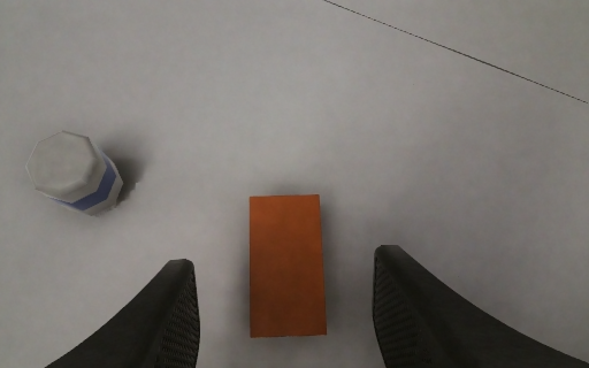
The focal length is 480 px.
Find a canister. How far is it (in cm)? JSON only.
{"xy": [84, 173], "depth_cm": 15.6}
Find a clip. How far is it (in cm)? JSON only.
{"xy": [273, 306], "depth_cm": 15.1}
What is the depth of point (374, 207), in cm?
18.6
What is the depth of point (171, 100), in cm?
19.8
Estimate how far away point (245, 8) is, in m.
0.213
